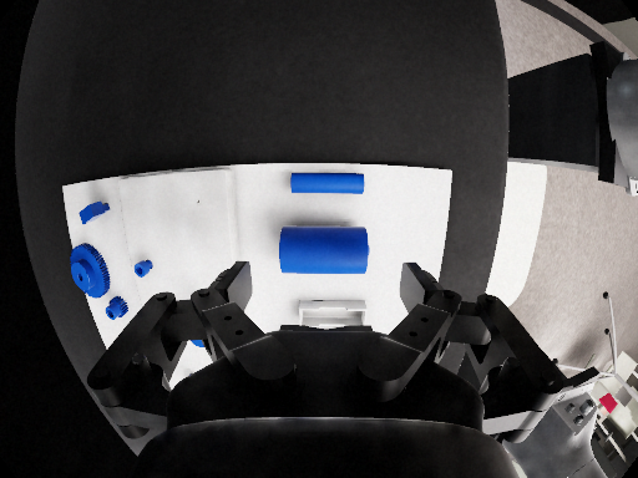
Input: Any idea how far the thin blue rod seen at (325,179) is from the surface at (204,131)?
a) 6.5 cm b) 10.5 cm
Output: b
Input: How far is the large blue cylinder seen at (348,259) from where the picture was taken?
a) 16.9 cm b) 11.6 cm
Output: a
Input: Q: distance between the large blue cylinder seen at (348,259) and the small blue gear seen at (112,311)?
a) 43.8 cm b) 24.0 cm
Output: b
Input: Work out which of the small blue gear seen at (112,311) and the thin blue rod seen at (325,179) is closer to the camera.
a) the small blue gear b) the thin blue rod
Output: b
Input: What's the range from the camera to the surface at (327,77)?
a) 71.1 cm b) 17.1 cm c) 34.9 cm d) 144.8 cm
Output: b
